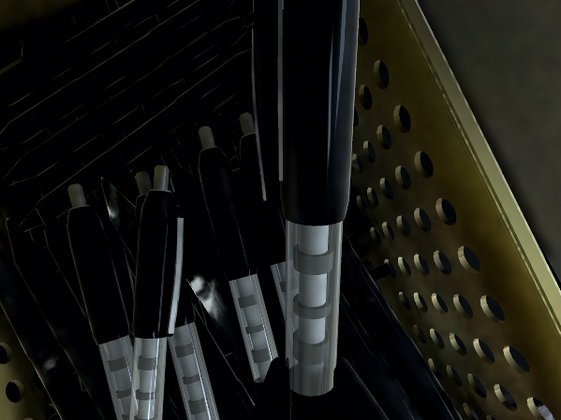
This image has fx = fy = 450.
What's nearer the camera in this picture, point x=239, y=356 or point x=97, y=210? -> point x=239, y=356
The black pen located at x=111, y=308 is how far from the camera in centimetres? -> 15.0 centimetres
Guess how far point x=124, y=114 is from the lens. (in centimetres) -> 20.4 centimetres
Depth to point x=60, y=307, please. (in centimetres) -> 15.9 centimetres
Give the depth of point x=404, y=359 relative to the camera. (in centimetres) -> 16.0 centimetres
How far into the scene is point x=288, y=409, counting from the camera in centimetres? -> 7.3 centimetres
camera to point x=61, y=338 distance pls
(in centimetres) -> 15.7 centimetres
